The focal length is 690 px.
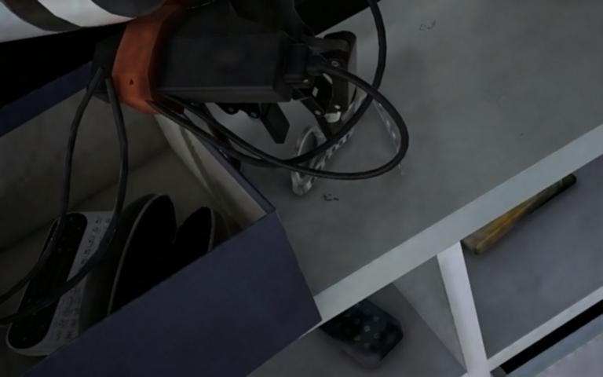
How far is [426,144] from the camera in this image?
22.78 inches

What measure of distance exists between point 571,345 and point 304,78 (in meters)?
0.439

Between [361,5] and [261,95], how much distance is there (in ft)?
1.156

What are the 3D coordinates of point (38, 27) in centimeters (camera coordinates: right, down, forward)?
(-12.5, -7.7, 32.9)

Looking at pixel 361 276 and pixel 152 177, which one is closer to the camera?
pixel 361 276

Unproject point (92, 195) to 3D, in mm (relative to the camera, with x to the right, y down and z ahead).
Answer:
(-194, 6, 640)

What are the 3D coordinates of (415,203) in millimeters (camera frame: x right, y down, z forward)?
(88, 11, 534)

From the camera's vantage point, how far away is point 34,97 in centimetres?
56.3

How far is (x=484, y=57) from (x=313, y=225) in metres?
0.238

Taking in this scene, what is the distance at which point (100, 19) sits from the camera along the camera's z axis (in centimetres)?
31.8

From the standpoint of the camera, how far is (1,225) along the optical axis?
0.607 metres

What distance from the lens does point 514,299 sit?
685 mm

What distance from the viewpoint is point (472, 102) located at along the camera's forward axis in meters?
0.599

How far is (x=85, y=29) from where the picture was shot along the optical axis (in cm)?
59.2

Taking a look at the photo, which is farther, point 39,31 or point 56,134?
point 56,134

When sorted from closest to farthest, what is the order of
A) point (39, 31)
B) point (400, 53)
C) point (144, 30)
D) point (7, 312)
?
point (39, 31) → point (144, 30) → point (7, 312) → point (400, 53)

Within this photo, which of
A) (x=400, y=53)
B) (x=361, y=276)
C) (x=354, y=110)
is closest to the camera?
(x=361, y=276)

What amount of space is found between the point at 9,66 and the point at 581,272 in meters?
0.564

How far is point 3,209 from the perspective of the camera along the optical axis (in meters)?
0.600

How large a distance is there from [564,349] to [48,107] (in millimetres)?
518

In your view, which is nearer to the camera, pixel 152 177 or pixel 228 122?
pixel 152 177

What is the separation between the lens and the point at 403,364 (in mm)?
671

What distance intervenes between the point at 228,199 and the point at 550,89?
0.934 feet
